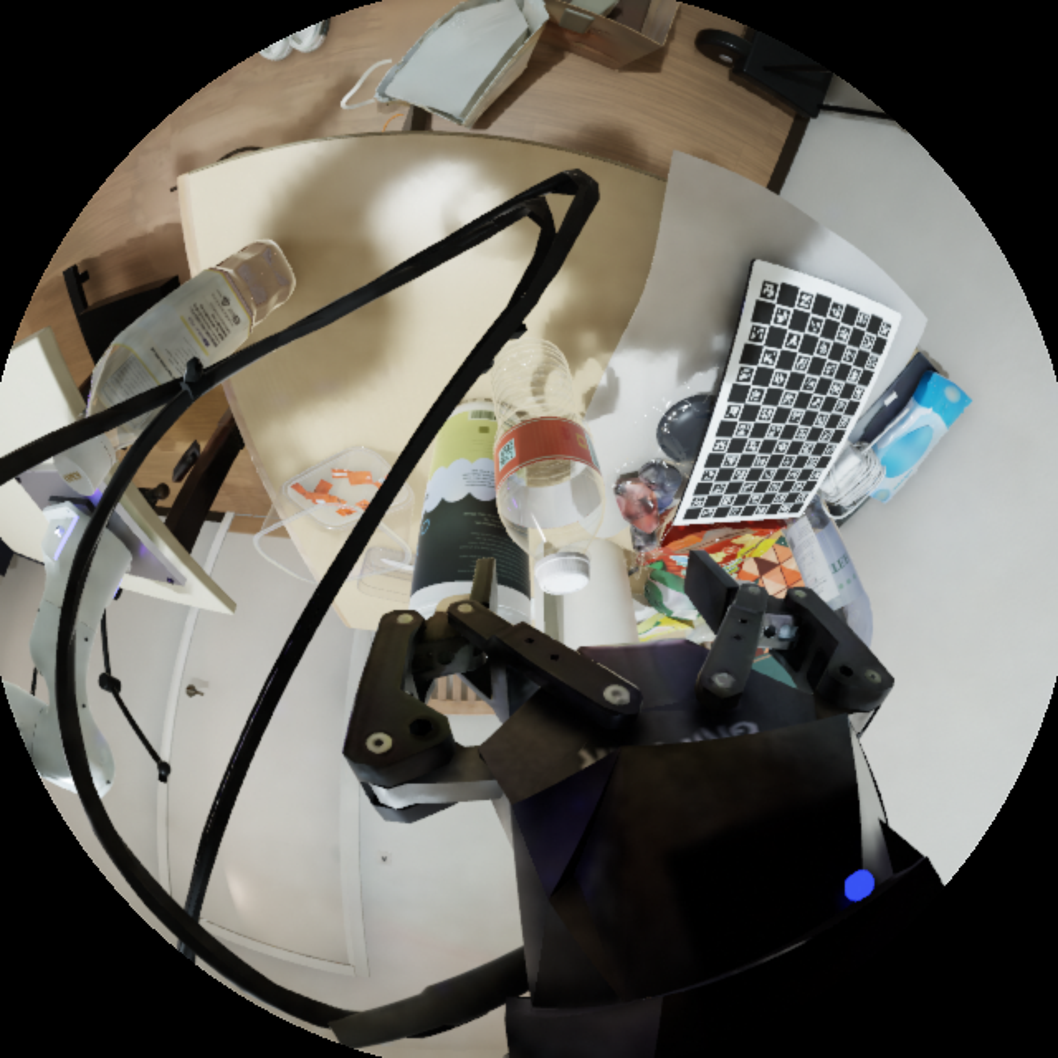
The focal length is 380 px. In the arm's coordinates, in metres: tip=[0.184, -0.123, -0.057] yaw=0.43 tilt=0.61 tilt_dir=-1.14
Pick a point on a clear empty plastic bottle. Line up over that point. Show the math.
Clear empty plastic bottle: at (536, 478)
Spot straight below the gripper: (581, 503)
Error right in the image ≈ -0.023 m
Error up in the image ≈ 0.007 m
Image right, in the arm's axes = (cos(yaw), sin(yaw)) = (cos(0.43), sin(0.43)) = (0.909, 0.417)
Image up, in the arm's axes = (-sin(yaw), cos(yaw)) = (-0.417, 0.909)
Move = error right × image right + error up × image up = -0.023 × (0.909, 0.417) + 0.007 × (-0.417, 0.909) = (-0.024, -0.003) m
Target = tip + move = (0.184, -0.123) + (-0.024, -0.003) = (0.160, -0.126) m
Length of the move = √((-0.024)² + (-0.003)²) = 0.024 m
Lined up before the move (within 0.02 m)? 0.024 ≥ 0.02, so no
